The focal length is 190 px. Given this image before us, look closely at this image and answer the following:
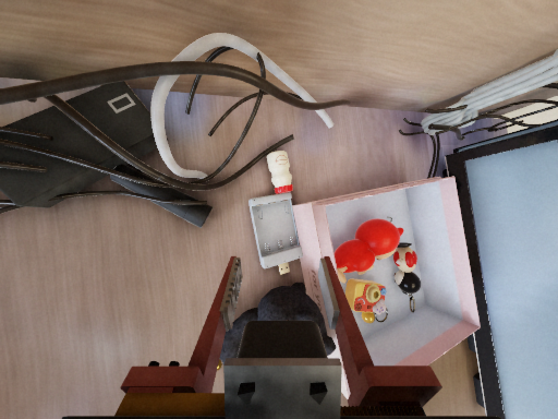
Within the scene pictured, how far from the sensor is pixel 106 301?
0.167m

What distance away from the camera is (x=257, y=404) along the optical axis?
0.045 meters

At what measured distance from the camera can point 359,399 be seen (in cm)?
7.8

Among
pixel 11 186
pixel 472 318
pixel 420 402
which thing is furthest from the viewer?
pixel 472 318

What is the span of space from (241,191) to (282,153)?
0.061 metres

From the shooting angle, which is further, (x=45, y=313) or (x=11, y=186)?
(x=45, y=313)

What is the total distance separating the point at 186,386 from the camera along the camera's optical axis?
0.069 metres

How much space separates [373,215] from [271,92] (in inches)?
8.58

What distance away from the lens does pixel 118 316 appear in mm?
169

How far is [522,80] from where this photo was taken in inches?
7.97

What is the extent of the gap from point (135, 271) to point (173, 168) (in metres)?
0.108

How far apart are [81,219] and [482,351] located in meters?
0.557

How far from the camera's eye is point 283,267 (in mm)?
215

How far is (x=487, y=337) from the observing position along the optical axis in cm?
29.7

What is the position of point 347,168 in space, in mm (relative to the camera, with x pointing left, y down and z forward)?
(-93, -56, 262)

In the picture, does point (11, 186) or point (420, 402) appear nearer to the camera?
point (420, 402)

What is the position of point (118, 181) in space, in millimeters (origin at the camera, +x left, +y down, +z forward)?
(136, -23, 162)
